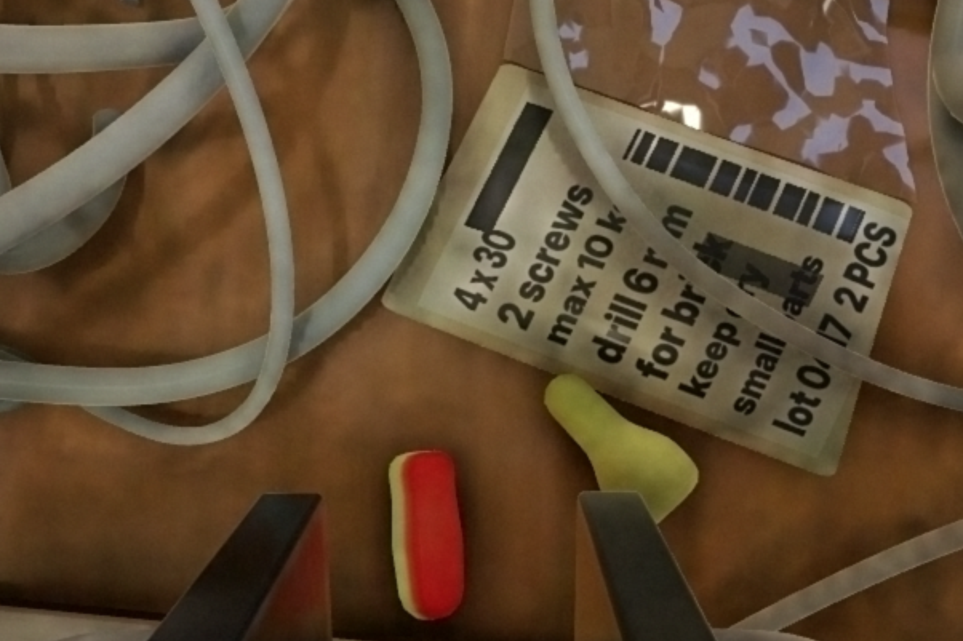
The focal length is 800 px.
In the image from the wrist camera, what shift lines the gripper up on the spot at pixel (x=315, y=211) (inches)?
1.0 to the left / 1.6 up
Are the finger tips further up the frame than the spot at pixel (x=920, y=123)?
no
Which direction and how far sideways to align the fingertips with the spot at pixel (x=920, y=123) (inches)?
3.1 to the right
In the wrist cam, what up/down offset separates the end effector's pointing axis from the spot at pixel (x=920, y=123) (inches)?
2.2 up
